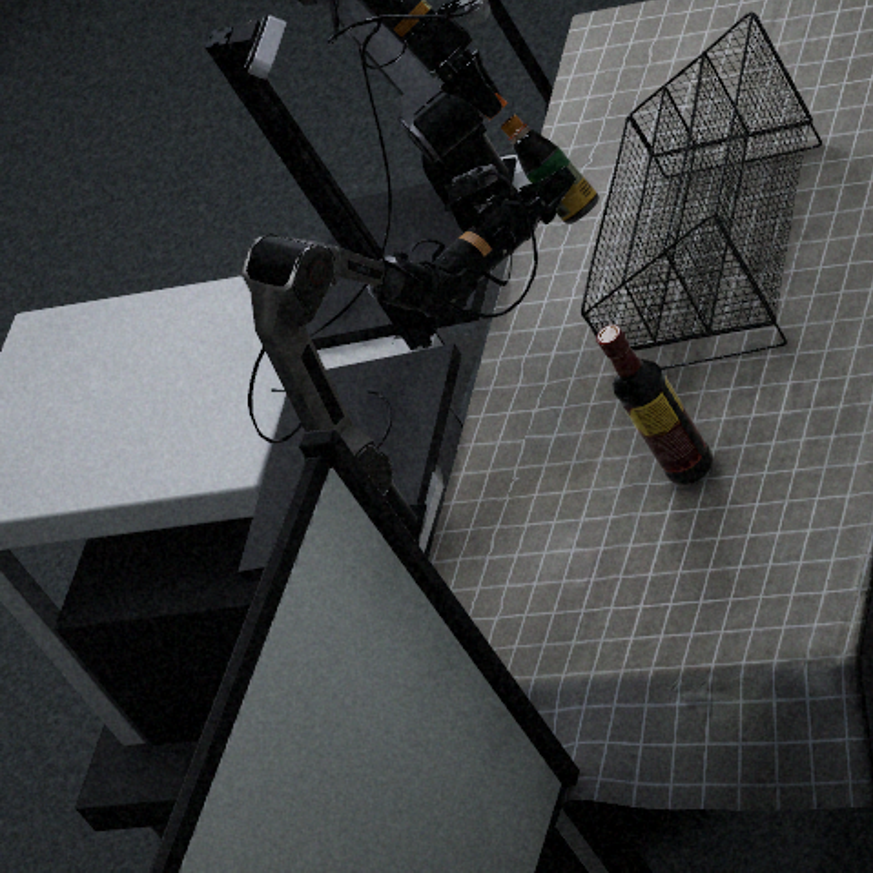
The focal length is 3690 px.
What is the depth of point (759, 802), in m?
4.170
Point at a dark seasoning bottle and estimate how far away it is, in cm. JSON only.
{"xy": [638, 381], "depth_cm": 433.0}
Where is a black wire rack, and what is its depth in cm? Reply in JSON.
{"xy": [635, 124], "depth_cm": 477.6}
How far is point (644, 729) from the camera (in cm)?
423.2
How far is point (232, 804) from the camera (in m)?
3.634
